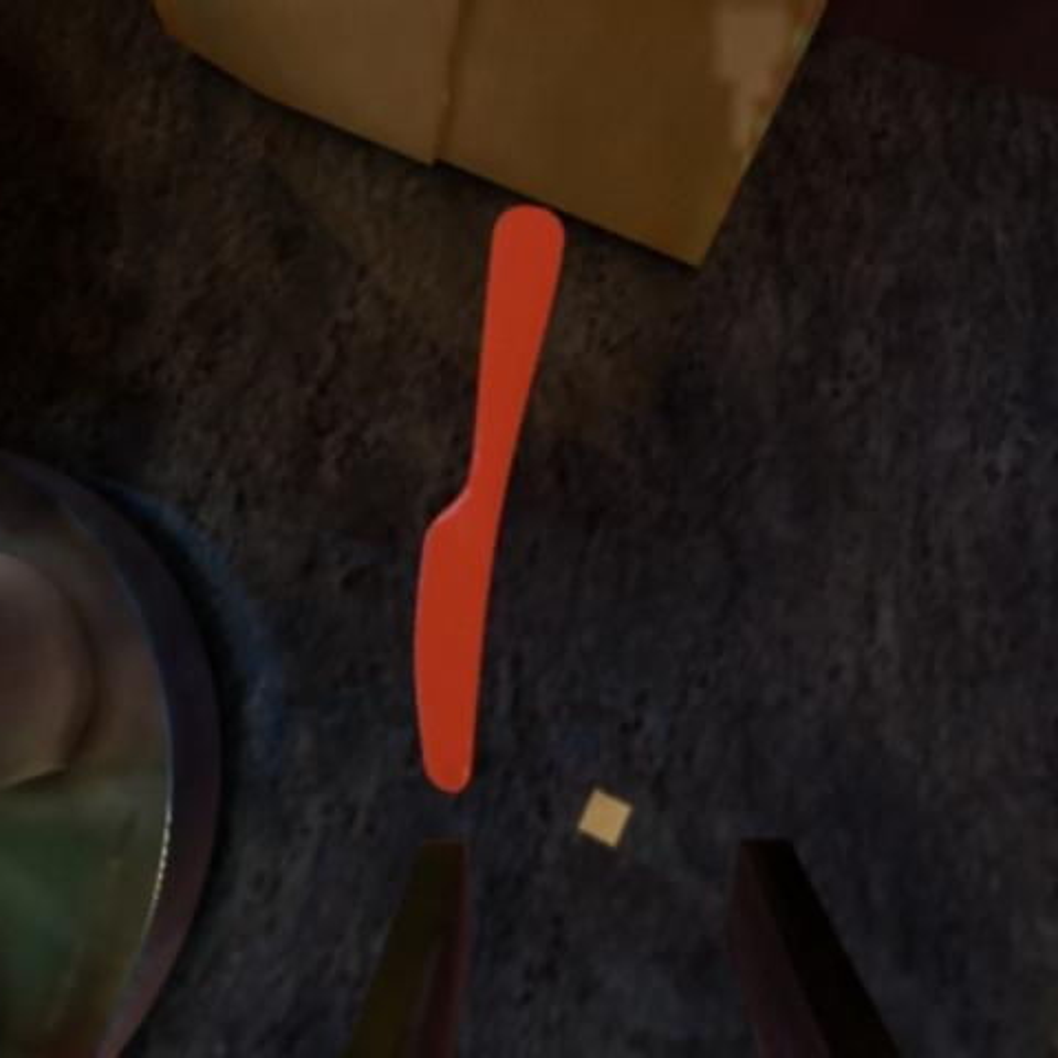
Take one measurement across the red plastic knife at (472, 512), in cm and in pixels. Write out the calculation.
Physical span ≈ 16.9 cm
Edge pixels: (427, 771), (527, 205)
Span in pixels = √((527 - 427)² + (771 - 205)²) = 575 px
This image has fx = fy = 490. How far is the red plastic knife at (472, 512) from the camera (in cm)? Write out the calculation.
Distance = focal length · physical span / span in pixels = 490 · 16.9 / 575 = 14.4 cm
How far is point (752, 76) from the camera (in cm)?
9.8
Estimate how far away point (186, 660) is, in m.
0.125
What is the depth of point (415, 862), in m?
0.069
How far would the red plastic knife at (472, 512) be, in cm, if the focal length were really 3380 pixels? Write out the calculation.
Distance = focal length · physical span / span in pixels = 3380 · 16.9 / 575 = 99.3 cm
